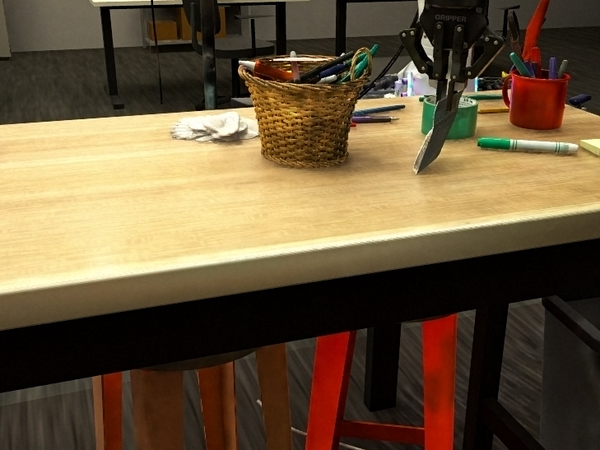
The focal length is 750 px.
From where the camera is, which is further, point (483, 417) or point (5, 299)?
point (483, 417)

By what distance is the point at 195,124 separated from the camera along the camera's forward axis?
111.3 cm

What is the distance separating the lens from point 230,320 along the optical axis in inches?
29.85

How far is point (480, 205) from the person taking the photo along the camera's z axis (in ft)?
2.79

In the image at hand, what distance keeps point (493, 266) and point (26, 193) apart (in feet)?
1.78

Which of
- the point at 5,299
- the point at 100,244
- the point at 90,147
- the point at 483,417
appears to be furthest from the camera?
the point at 483,417

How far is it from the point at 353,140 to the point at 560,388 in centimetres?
87.0

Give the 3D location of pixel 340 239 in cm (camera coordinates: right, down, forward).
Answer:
(4.1, 1.5, 75.9)

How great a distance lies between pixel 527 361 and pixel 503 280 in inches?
62.30

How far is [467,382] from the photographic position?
2.21 meters

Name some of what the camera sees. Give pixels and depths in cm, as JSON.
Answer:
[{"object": "red mug", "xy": [537, 100], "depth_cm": 113.4}, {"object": "wicker basket", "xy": [329, 139], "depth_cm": 96.3}]

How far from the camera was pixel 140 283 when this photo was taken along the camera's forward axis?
69.4cm

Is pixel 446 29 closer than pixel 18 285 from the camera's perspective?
No

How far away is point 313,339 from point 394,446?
576 mm

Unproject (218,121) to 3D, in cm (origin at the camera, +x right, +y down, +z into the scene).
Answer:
(-11.9, -15.2, 111.3)

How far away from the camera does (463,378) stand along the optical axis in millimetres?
2238

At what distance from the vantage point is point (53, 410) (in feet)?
6.90

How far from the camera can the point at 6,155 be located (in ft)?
3.35
